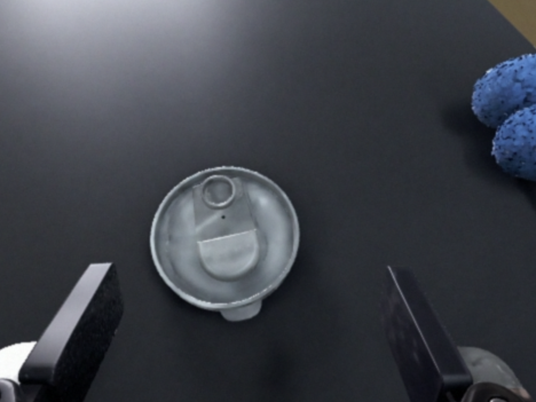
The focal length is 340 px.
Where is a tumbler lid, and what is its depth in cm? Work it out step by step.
Position in the image: (210, 254)
Opposite edges: (191, 304), (257, 172)
Apparent size = √((257 − 191)² + (304 − 172)²) = 148 px
Actual size ≈ 8.8 cm
Distance = focal length × actual size / apparent size = 340 × 8.8 / 148 = 20.2 cm
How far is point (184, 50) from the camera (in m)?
0.343
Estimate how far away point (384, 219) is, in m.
0.225
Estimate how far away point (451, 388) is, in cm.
7.3
